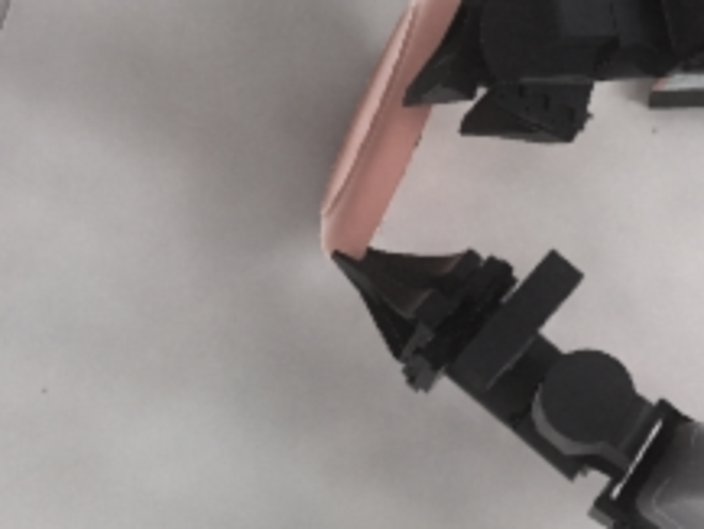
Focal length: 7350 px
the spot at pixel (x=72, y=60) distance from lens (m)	4.67
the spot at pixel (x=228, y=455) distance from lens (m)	4.60
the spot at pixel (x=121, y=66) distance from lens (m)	4.66
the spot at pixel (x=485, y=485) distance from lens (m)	4.60
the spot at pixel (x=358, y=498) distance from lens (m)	4.60
